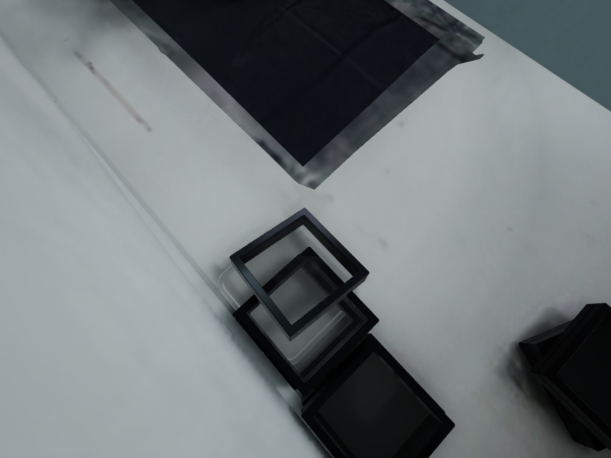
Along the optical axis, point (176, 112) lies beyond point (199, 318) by 146 mm.
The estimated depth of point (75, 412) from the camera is 69 mm.
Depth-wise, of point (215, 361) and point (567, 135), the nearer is point (215, 361).
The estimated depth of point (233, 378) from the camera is 200 mm.
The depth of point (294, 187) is 363 mm.
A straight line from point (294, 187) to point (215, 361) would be 221 mm long.
